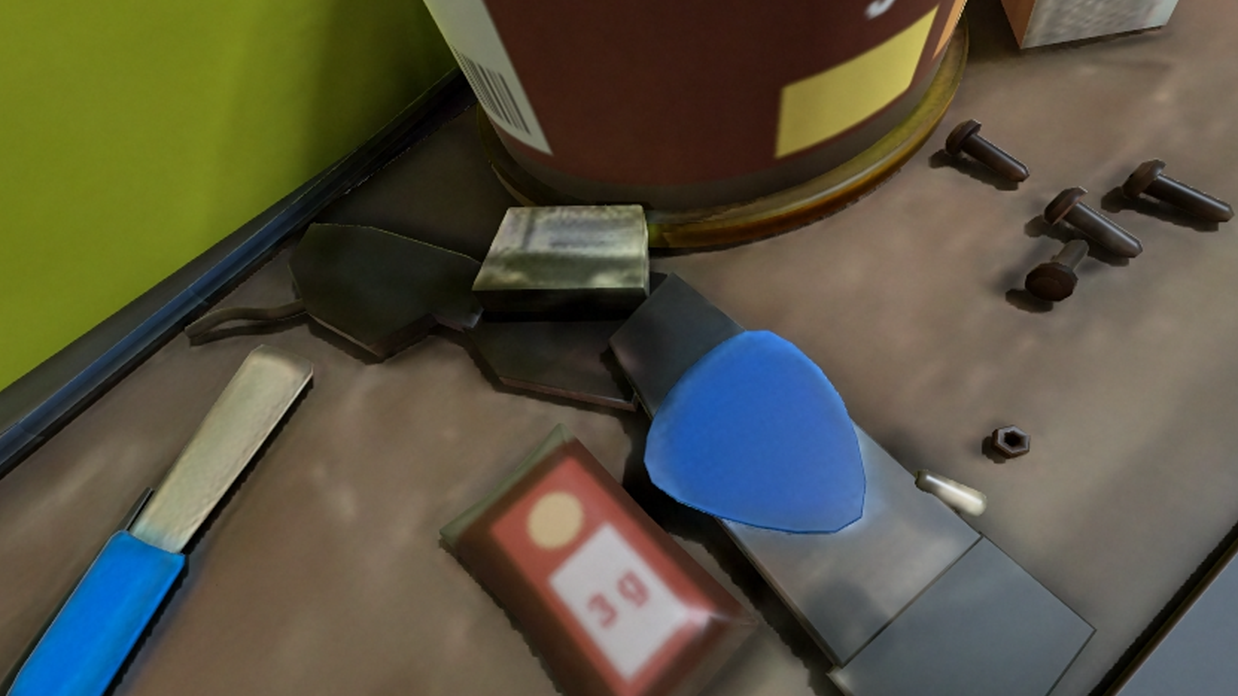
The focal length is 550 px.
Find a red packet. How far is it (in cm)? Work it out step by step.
Position in the image: (607, 561)
Opposite edges: (540, 651), (670, 535)
Size in the image = √((670 − 540)² + (651 − 535)²) = 174 px
True size ≈ 2.2 cm
Distance from the camera = focal length × true size / size in the image = 550 × 2.2 / 174 = 7.0 cm
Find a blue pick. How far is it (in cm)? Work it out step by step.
Position in the image: (721, 455)
Opposite edges: (661, 403), (860, 453)
Size in the image = √((860 − 661)² + (453 − 403)²) = 205 px
True size ≈ 2.7 cm
Distance from the camera = focal length × true size / size in the image = 550 × 2.7 / 205 = 7.2 cm
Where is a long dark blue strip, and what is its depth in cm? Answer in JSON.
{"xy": [99, 371], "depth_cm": 11.3}
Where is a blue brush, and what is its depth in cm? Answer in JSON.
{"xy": [64, 671], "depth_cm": 8.1}
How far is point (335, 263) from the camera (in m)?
0.111
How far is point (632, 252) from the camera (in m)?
0.090
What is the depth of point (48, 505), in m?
0.106
